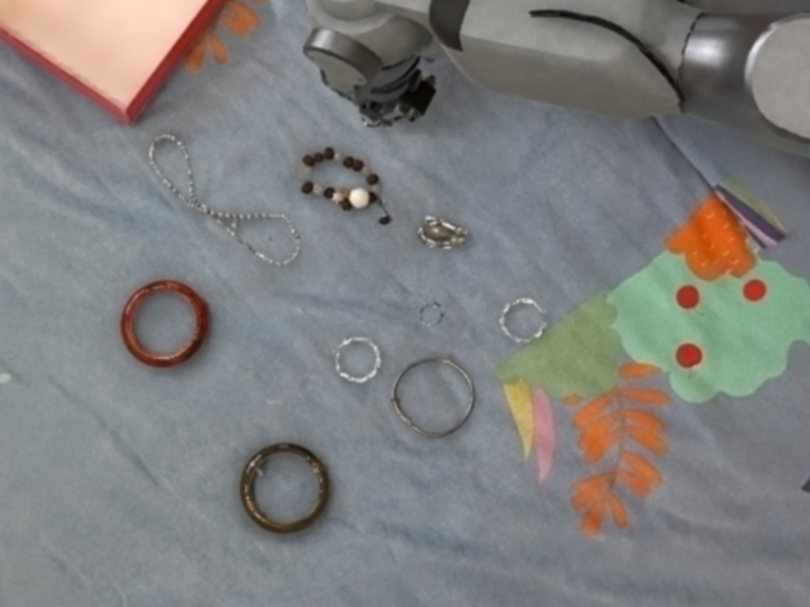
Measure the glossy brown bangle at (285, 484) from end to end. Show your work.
Real size ≈ 7.6 cm
Edges: (285, 443), (285, 533)
Size in pixels = 533 - 443 = 90 px
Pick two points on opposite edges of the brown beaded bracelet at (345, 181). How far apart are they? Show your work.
Real size ≈ 4.3 cm
Edges: (338, 202), (354, 159)
Size in pixels = √((354 - 338)² + (202 - 159)²) = 46 px
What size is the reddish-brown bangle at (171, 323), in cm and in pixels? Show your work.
Real size ≈ 7.7 cm
Edges: (120, 323), (208, 323)
Size in pixels = 208 - 120 = 88 px
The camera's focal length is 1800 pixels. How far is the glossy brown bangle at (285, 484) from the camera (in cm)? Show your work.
Depth = focal length × real size / size in pixels = 1800 × 7.6 / 90 = 152.0 cm
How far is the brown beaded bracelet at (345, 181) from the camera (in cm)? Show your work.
Depth = focal length × real size / size in pixels = 1800 × 4.3 / 46 = 168.3 cm
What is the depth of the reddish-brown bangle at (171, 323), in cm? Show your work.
Depth = focal length × real size / size in pixels = 1800 × 7.7 / 88 = 157.5 cm
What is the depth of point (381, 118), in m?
1.556
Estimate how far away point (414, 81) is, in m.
1.450
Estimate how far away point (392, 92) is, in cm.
144.9
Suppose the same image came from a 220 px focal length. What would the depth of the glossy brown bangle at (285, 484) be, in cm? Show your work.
Depth = focal length × real size / size in pixels = 220 × 7.6 / 90 = 18.6 cm
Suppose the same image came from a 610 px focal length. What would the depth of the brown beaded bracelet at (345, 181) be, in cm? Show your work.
Depth = focal length × real size / size in pixels = 610 × 4.3 / 46 = 57.0 cm
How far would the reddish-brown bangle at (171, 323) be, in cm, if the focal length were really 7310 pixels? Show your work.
Depth = focal length × real size / size in pixels = 7310 × 7.7 / 88 = 639.6 cm
